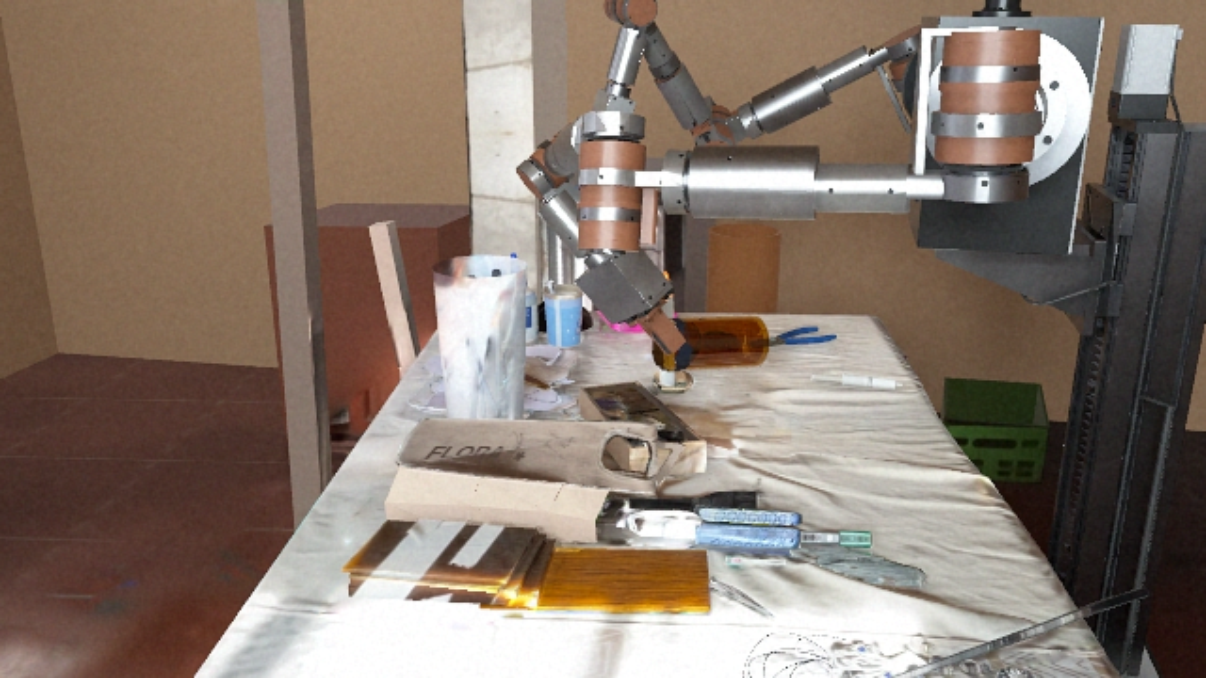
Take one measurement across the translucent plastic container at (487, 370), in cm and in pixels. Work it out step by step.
True size ≈ 10.4 cm
Edges: (439, 338), (525, 338)
Size in the image = 525 - 439 = 86 px
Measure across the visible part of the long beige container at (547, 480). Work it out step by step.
True size ≈ 28.5 cm
Edges: (396, 478), (661, 482)
Size in the image = √((661 - 396)² + (482 - 478)²) = 265 px
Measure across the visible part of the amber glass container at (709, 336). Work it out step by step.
True size ≈ 7.3 cm
Edges: (708, 316), (711, 368)
Size in the image = √((711 - 708)² + (368 - 316)²) = 52 px
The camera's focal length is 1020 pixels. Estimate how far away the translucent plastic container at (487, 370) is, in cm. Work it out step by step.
Depth = focal length × true size / size in the image = 1020 × 10.4 / 86 = 123.3 cm
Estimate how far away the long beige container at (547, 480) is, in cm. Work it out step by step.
Depth = focal length × true size / size in the image = 1020 × 28.5 / 265 = 109.7 cm
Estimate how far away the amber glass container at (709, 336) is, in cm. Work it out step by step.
Depth = focal length × true size / size in the image = 1020 × 7.3 / 52 = 143.2 cm
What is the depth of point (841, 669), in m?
0.878
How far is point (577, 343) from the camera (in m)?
1.732
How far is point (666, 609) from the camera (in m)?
0.967
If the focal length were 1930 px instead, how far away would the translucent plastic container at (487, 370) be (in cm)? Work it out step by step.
Depth = focal length × true size / size in the image = 1930 × 10.4 / 86 = 233.4 cm
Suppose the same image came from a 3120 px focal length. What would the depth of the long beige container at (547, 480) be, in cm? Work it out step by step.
Depth = focal length × true size / size in the image = 3120 × 28.5 / 265 = 335.5 cm
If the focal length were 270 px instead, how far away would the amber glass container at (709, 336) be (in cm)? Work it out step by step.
Depth = focal length × true size / size in the image = 270 × 7.3 / 52 = 37.9 cm
